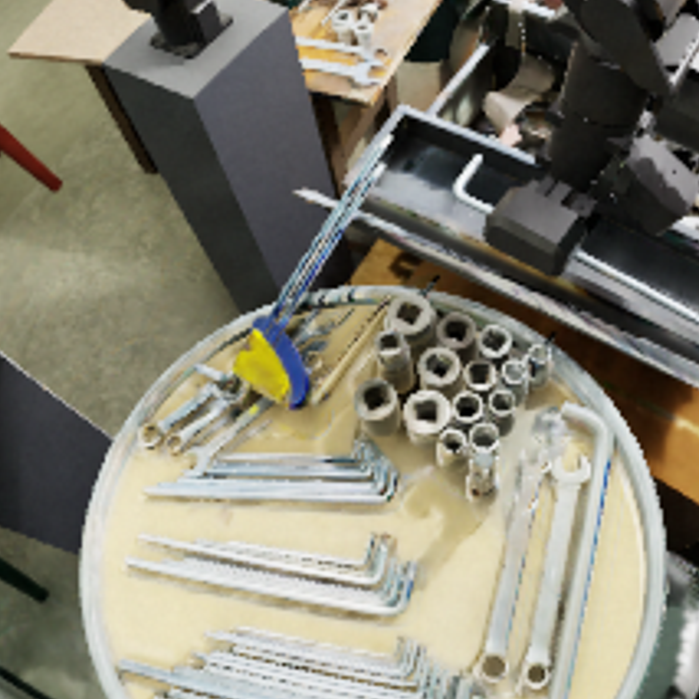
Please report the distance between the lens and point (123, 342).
about 1248 mm
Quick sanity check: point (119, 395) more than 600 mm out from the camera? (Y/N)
Y
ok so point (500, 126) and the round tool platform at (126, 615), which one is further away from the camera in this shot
point (500, 126)
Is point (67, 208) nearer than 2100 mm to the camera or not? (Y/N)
Y
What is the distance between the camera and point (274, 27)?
about 687 mm
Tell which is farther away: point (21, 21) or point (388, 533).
point (21, 21)
